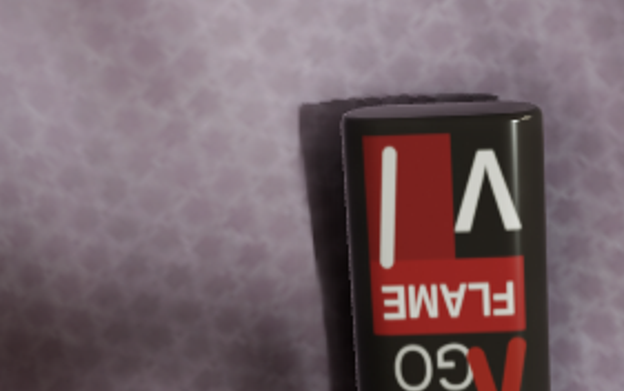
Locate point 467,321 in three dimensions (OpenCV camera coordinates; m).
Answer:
(0.018, 0.015, 0.171)

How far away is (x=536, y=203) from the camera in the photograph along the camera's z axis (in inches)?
6.64

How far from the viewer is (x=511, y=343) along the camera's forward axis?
171 millimetres

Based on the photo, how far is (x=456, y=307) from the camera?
0.171m

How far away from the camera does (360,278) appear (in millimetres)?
173

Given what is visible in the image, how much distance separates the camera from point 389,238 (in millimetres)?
170

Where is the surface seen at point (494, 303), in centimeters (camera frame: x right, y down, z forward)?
(2.1, 1.3, 17.0)

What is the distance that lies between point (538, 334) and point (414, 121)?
3.0 centimetres

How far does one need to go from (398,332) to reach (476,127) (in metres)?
0.026

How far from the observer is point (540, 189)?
0.169m

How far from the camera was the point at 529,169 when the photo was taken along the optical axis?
0.167m

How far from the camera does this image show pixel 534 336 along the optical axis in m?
0.172

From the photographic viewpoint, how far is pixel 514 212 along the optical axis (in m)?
0.168

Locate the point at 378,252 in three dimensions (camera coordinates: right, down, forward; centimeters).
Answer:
(0.8, 0.7, 17.1)

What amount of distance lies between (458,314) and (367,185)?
19 millimetres

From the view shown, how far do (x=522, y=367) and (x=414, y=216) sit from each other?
0.023m
